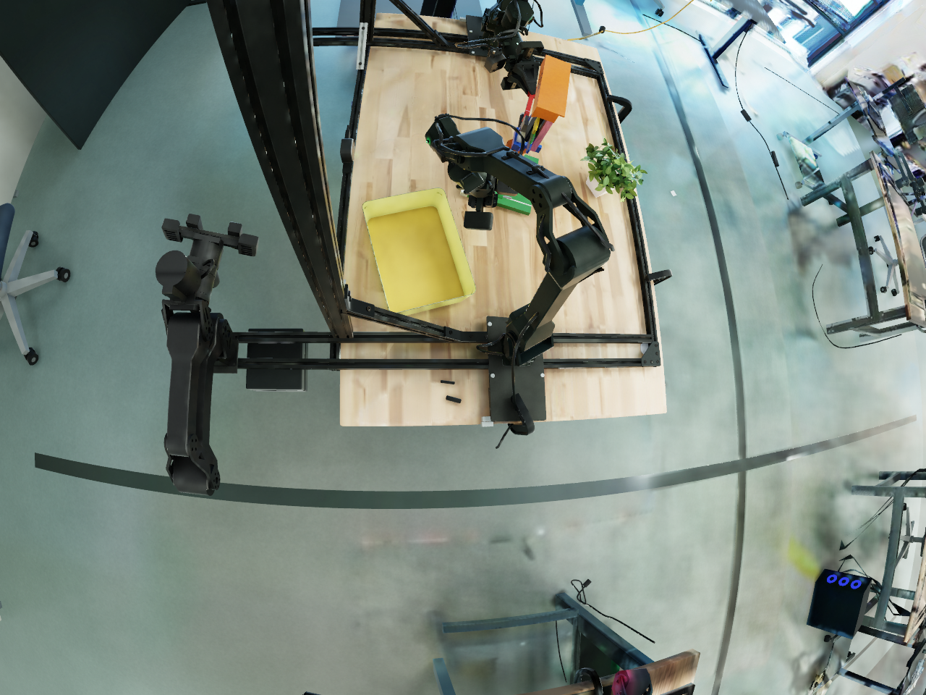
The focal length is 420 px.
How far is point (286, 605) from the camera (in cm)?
135.3
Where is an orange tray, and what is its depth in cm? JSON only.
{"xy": [546, 90], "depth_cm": 62.0}
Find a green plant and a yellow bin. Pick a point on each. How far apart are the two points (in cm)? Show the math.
Green plant: pixel (598, 176), depth ~ 89.7 cm
Yellow bin: pixel (409, 287), depth ~ 86.5 cm
Offset in the image plane ~ 51.3 cm
Depth offset = 89.7 - 86.5 = 3.2 cm
Total distance = sqrt(offset in the image plane**2 + depth offset**2) = sqrt(51.3**2 + 3.2**2) = 51.4 cm
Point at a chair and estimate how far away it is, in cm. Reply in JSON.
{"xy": [6, 229], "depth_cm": 88.9}
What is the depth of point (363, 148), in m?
0.903
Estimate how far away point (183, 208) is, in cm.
152.9
